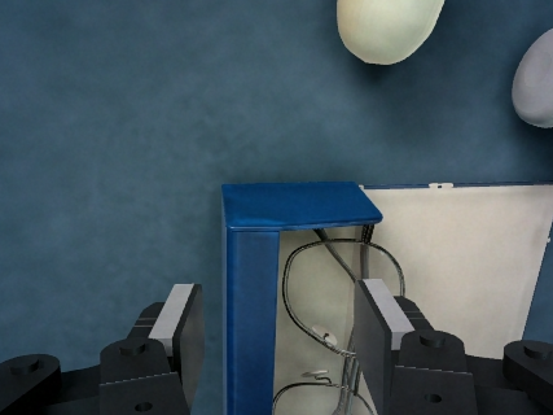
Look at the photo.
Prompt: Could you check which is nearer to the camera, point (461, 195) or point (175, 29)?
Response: point (175, 29)

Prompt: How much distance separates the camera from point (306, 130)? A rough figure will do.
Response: 21 cm

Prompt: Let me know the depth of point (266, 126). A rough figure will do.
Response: 21 cm

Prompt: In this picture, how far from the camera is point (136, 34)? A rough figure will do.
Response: 19 cm

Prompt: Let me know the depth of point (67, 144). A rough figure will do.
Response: 20 cm

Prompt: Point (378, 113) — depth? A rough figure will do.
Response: 21 cm

